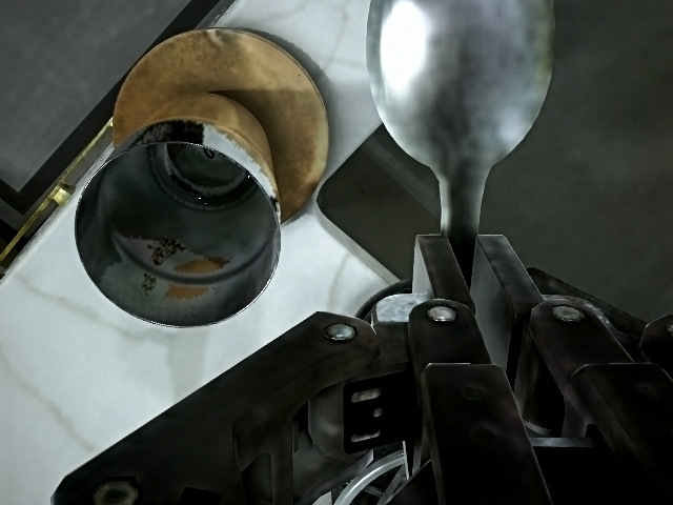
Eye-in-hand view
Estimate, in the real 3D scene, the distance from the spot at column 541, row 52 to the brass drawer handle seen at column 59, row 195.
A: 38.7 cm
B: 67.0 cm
B
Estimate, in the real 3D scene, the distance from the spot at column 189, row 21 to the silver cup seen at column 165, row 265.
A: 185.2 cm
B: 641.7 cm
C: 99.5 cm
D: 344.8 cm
C
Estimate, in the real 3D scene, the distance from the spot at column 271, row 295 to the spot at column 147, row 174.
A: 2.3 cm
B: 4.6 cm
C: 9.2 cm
C
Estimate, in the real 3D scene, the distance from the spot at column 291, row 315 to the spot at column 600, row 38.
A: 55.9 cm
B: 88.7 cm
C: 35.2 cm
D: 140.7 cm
C
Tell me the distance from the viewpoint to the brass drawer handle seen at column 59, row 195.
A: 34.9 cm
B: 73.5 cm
B
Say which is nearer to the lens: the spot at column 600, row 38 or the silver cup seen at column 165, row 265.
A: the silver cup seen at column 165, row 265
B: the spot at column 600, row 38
A
